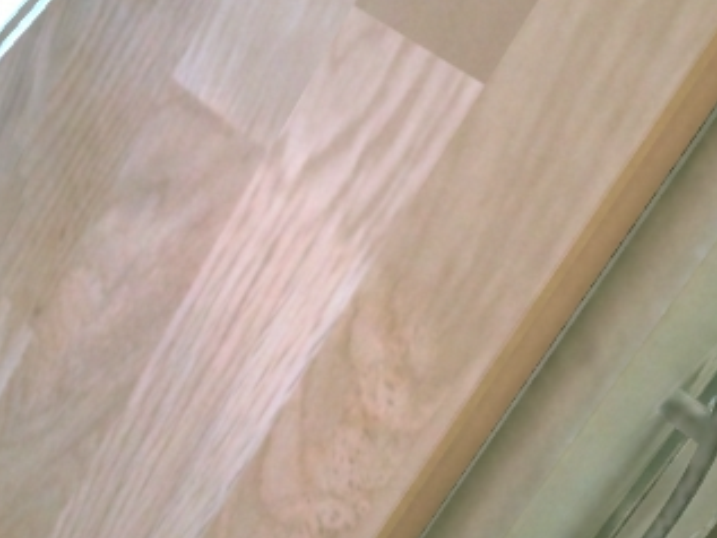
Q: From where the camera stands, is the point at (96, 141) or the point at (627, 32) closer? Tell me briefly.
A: The point at (627, 32) is closest.
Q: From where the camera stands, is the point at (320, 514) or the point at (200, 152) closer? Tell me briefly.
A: The point at (320, 514) is closest.
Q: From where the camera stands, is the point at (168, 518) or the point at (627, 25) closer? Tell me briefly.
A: The point at (627, 25) is closest.
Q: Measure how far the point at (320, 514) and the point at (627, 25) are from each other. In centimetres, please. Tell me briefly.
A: 14.4 centimetres or so.
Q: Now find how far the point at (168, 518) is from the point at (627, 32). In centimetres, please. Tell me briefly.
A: 18.4 centimetres
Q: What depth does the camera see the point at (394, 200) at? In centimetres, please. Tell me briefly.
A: That's 21.0 centimetres.
